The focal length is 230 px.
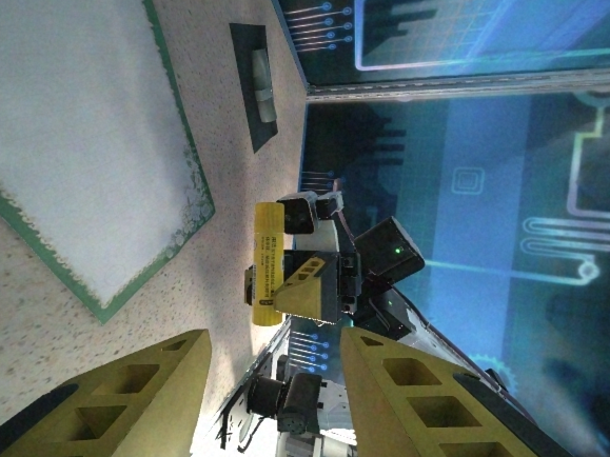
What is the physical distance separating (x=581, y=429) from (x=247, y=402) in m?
0.846

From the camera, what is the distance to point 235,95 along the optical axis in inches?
12.94

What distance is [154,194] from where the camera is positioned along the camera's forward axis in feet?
0.693

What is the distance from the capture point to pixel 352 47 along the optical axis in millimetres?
578

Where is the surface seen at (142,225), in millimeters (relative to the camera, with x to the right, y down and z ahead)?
(-147, -3, 203)

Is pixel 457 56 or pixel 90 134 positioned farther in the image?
pixel 457 56

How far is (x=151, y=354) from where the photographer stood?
0.066m

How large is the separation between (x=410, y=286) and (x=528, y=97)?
601 mm

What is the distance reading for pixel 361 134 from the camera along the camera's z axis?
29.53 inches

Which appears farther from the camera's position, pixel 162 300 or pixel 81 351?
pixel 162 300

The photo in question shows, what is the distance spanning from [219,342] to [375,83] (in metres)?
0.774

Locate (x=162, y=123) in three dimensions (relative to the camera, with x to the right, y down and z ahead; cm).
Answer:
(-13.6, -9.9, 21.2)

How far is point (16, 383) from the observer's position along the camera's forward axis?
133mm

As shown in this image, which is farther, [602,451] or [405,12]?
[602,451]

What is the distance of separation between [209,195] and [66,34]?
17.6cm

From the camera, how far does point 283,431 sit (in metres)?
0.439

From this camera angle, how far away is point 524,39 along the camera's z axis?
530 millimetres
